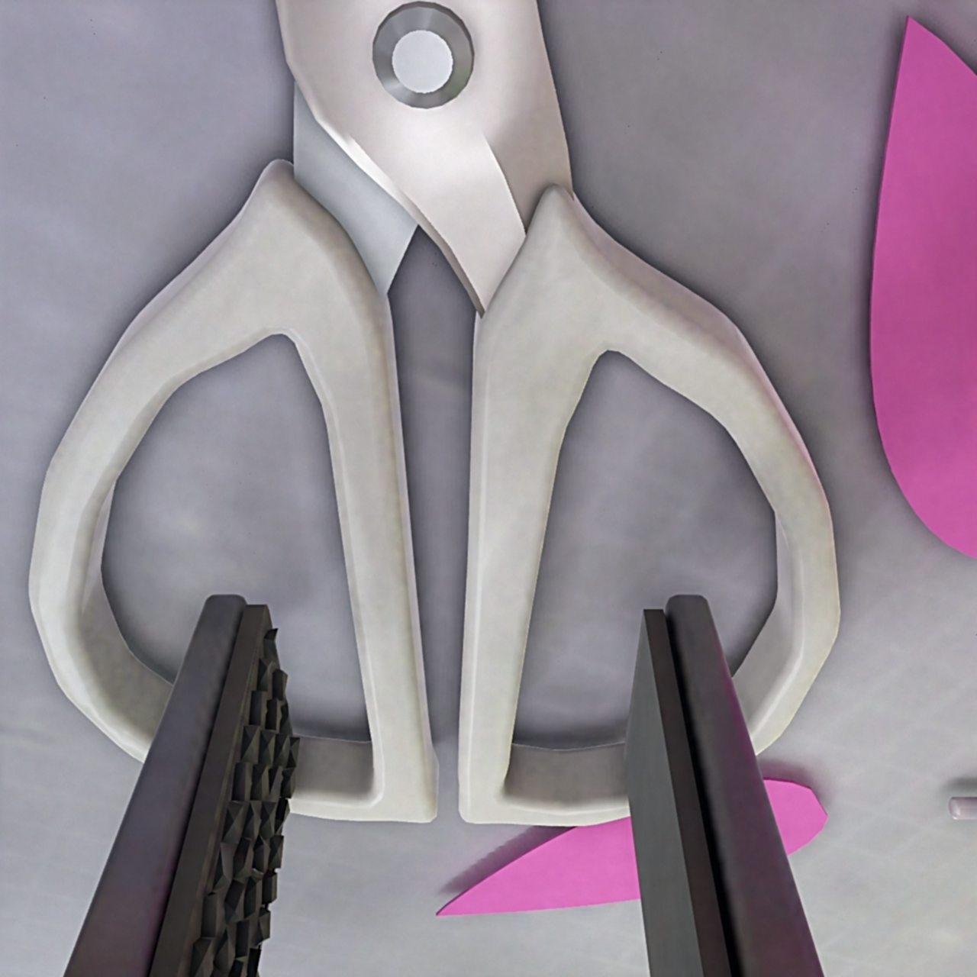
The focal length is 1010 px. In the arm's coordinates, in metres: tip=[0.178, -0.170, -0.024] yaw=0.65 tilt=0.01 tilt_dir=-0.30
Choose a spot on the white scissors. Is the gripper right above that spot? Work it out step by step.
White scissors: pixel (407, 128)
Spot straight below the gripper: (461, 575)
Offset right in the image: about -0.003 m
Offset up in the image: about 0.057 m
Image right, in the arm's axes = (cos(yaw), sin(yaw)) = (cos(0.65), sin(0.65)) = (0.796, 0.605)
Image up, in the arm's axes = (-sin(yaw), cos(yaw)) = (-0.605, 0.796)
Move = offset right * image right + offset up * image up = -0.003 * (0.796, 0.605) + 0.057 * (-0.605, 0.796) = (-0.037, 0.044) m
New position = tip + move = (0.178, -0.170) + (-0.037, 0.044) = (0.141, -0.126) m
Distance to move = sqrt((-0.037)^2 + 0.044^2) = 0.057 m
Lined up (within 0.02 m)? 0.057 >= 0.02, so no
